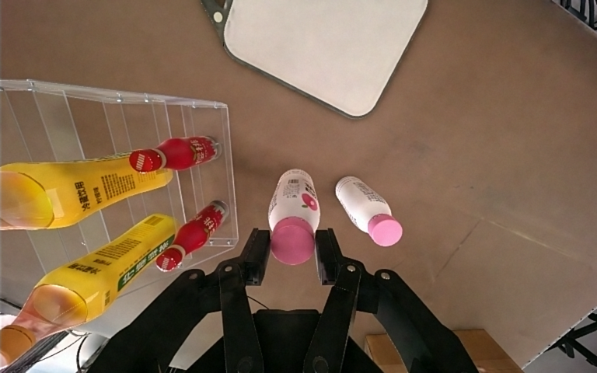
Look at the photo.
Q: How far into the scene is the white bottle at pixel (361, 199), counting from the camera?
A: 29.2 centimetres
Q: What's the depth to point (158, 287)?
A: 50.9 centimetres
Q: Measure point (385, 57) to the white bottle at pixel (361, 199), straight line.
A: 27.0 centimetres
